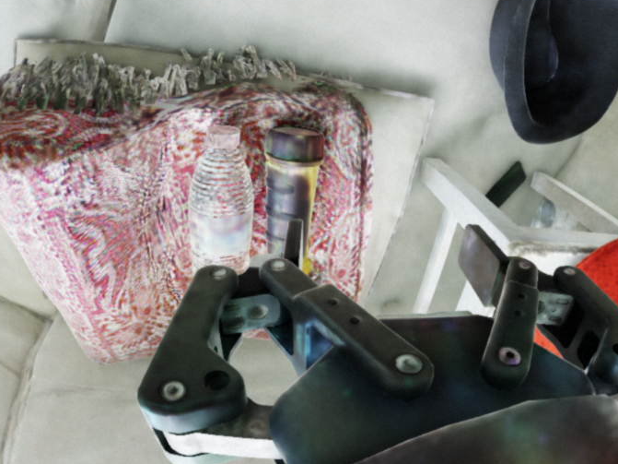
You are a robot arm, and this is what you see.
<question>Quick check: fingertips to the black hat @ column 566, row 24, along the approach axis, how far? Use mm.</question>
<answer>270 millimetres</answer>
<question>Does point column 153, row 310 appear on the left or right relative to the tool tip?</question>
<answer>Left</answer>
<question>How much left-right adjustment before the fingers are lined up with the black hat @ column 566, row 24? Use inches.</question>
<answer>12 inches to the right</answer>
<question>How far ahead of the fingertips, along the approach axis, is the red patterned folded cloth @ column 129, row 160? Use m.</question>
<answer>0.11 metres</answer>
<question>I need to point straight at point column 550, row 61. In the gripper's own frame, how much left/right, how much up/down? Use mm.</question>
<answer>243 millimetres to the right; 107 millimetres up</answer>
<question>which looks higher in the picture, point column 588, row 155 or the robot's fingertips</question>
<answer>Point column 588, row 155</answer>
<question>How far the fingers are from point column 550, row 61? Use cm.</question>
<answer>35 centimetres</answer>
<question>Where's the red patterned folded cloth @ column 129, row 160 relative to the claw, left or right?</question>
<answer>Left</answer>
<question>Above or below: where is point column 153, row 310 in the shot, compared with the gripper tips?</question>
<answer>Below</answer>
